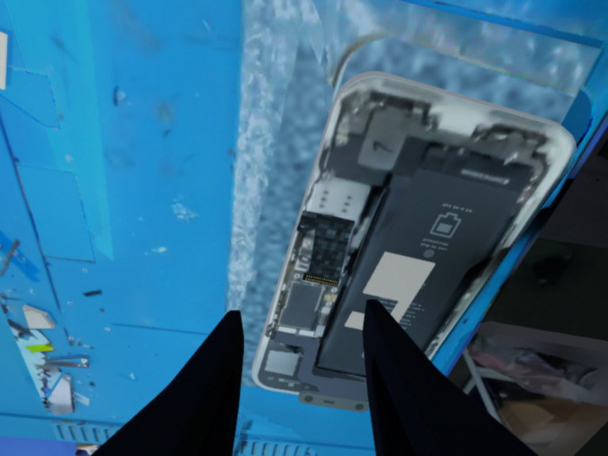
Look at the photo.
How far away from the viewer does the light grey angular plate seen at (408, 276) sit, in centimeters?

13.2 centimetres

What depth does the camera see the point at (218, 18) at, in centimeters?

9.9 centimetres

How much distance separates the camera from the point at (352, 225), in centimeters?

12.2 centimetres

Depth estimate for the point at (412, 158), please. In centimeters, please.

10.9 centimetres

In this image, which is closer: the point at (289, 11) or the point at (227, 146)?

the point at (289, 11)

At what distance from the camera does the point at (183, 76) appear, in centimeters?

10.7 centimetres

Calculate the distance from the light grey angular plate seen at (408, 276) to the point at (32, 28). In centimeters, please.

13.2 centimetres

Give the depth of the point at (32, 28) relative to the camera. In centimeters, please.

10.1 centimetres

